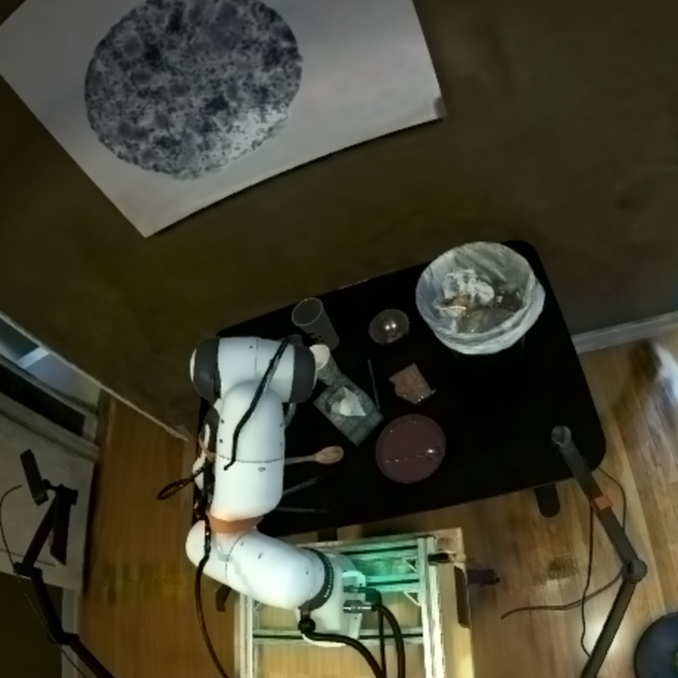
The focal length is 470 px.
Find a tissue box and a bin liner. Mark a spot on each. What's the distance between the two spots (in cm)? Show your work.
Tissue box: pixel (354, 423), depth ≈ 119.4 cm
Bin liner: pixel (509, 277), depth ≈ 111.5 cm
Difference in the image plane ≈ 52.8 cm
Depth difference = 119.4 − 111.5 = 7.9 cm
Total distance = √(difference in the image plane² + depth difference²) = √(52.8² + 7.9²) = 53.4 cm
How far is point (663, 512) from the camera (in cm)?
160.8
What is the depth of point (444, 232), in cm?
139.0
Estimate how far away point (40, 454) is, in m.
2.181
